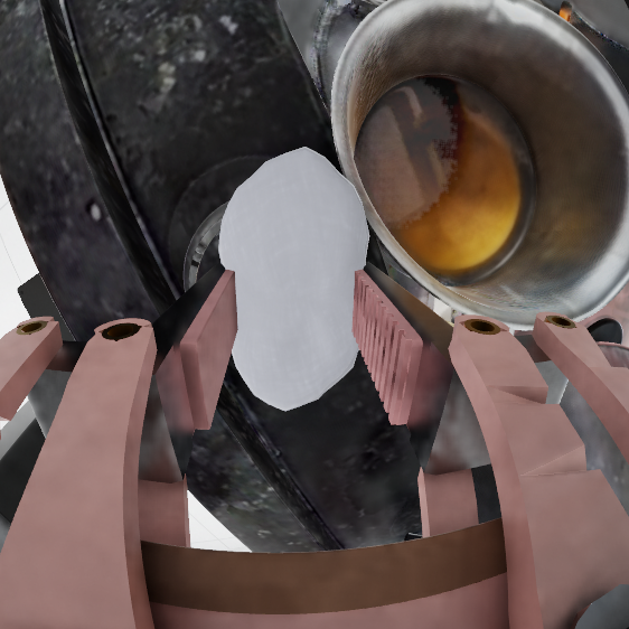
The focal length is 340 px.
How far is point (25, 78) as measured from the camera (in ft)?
0.261

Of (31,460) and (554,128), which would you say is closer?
(554,128)

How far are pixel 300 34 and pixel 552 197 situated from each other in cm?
22.8

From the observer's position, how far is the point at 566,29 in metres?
0.084

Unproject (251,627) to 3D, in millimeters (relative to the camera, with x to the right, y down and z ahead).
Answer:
(-4, 20, 15)

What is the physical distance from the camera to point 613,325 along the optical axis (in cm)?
20.6

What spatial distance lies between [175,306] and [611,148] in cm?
20.3

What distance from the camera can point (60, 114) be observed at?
0.296ft

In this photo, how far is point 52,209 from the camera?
10.4cm

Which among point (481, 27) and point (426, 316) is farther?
point (481, 27)

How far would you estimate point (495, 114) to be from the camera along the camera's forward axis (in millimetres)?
173

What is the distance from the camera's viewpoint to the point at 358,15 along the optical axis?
0.209 metres

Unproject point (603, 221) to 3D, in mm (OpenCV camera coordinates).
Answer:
(149, -45, 123)

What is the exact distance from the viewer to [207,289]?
0.079 meters

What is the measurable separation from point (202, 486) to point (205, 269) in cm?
12.3

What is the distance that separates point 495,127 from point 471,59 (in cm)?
5.0

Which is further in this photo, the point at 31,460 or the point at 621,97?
the point at 31,460

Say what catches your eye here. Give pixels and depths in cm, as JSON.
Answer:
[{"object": "metal pot", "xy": [499, 153], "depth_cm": 18.3}]
